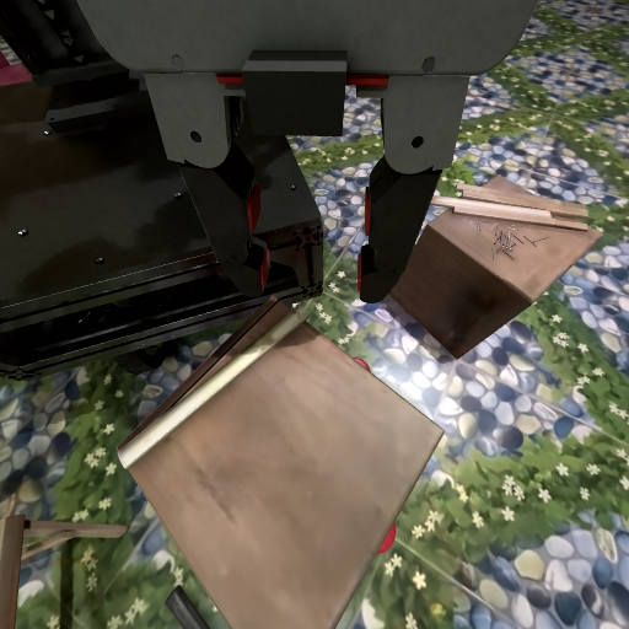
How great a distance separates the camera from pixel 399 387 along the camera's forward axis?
62.0cm

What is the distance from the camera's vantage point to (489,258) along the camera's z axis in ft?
1.549

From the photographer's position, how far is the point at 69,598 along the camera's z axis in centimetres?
47.7

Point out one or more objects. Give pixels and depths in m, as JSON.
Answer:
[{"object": "tan stick", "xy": [471, 195], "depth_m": 0.530}, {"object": "brown wooden box", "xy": [445, 294], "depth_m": 0.568}]

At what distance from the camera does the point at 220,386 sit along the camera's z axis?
0.266m

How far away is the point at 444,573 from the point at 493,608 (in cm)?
8.8

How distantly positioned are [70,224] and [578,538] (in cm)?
97.5

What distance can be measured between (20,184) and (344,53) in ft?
1.602

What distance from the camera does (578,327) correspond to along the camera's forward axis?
670 mm

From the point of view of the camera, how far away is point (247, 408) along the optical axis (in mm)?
264

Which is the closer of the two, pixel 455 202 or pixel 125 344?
pixel 125 344

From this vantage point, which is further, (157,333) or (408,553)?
(408,553)

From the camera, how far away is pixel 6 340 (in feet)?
1.234

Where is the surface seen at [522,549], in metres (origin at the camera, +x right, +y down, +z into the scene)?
(0.390, 0.441, 0.484)

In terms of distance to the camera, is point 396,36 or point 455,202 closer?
point 396,36

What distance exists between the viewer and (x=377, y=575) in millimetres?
476

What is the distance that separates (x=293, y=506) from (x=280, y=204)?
31.9cm

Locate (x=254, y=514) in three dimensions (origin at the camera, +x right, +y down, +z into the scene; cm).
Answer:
(-5.2, 17.4, 22.6)
